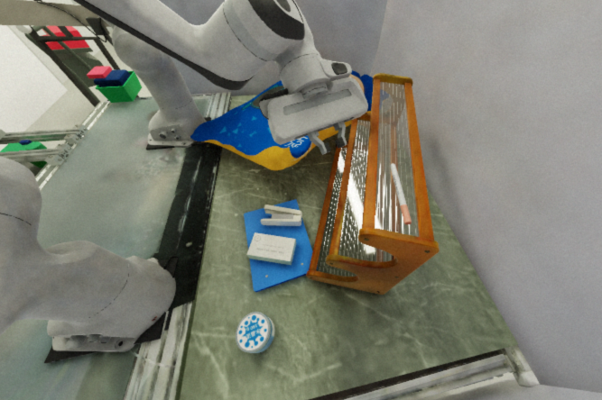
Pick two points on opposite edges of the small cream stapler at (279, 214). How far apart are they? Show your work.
Actual size ≈ 10.8 cm
Opposite edges: (266, 214), (302, 216)
Size in the image = √((302 - 266)² + (216 - 214)²) = 36 px
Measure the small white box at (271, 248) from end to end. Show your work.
Actual size ≈ 11.4 cm
Opposite edges: (250, 245), (294, 252)
Size in the image = √((294 - 250)² + (252 - 245)²) = 45 px
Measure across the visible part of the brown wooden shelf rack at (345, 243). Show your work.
Actual size ≈ 51.0 cm
Opposite edges: (366, 290), (412, 89)
Size in the image = √((412 - 366)² + (290 - 89)²) = 206 px
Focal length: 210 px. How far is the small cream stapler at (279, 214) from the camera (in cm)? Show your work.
Distance from the camera = focal length × actual size / size in the image = 210 × 10.8 / 36 = 63.0 cm
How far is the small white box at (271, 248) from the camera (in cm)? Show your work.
Distance from the camera = focal length × actual size / size in the image = 210 × 11.4 / 45 = 53.2 cm
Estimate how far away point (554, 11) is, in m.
0.36
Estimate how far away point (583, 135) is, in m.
0.34
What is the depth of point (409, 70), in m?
0.80
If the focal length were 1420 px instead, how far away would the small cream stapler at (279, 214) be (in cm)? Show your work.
Distance from the camera = focal length × actual size / size in the image = 1420 × 10.8 / 36 = 426.0 cm
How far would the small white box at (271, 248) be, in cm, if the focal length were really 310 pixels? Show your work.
Distance from the camera = focal length × actual size / size in the image = 310 × 11.4 / 45 = 78.5 cm
